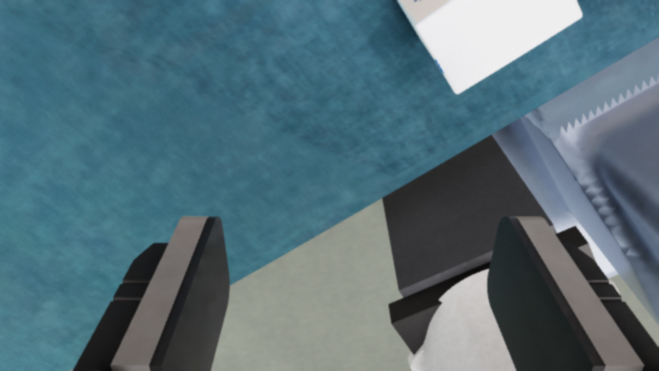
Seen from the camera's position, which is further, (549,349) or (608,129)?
(608,129)

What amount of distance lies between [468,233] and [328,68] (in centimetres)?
20.9

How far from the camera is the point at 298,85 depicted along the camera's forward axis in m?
0.34

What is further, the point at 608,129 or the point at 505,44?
the point at 608,129

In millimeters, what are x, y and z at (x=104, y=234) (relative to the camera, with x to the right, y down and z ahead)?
(-184, 40, 402)

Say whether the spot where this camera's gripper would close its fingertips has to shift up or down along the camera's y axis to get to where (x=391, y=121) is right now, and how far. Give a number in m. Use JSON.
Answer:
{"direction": "up", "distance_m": 0.061}

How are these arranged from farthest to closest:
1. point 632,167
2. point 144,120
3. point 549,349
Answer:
point 632,167, point 144,120, point 549,349

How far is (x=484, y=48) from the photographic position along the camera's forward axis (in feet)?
0.72

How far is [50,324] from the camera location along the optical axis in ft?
1.49

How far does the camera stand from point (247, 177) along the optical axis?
0.38 meters

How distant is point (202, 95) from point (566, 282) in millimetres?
304

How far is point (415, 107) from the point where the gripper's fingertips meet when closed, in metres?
0.26

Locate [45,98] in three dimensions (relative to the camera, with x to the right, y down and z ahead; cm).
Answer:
(-19.8, -6.1, 34.3)

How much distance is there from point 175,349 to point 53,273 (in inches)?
16.43

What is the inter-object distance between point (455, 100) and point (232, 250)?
21.4 cm

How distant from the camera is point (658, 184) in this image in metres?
0.42

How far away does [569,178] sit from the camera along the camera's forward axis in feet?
1.86

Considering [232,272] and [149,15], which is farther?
[232,272]

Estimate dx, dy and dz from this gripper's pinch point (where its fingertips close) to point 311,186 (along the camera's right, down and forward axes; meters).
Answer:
(-0.020, -0.014, 0.281)

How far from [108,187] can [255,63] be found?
0.15 metres

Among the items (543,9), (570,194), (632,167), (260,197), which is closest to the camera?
(543,9)

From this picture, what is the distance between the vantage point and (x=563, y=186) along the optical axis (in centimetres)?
67.3

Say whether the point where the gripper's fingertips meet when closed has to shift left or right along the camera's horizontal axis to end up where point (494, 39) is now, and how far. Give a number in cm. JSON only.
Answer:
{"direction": "right", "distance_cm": 6.7}

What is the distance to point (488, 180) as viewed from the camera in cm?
49.1

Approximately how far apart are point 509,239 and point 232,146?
0.29 m

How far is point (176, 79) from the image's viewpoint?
1.105 feet

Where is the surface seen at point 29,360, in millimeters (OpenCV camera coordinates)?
(-291, 169, 478)
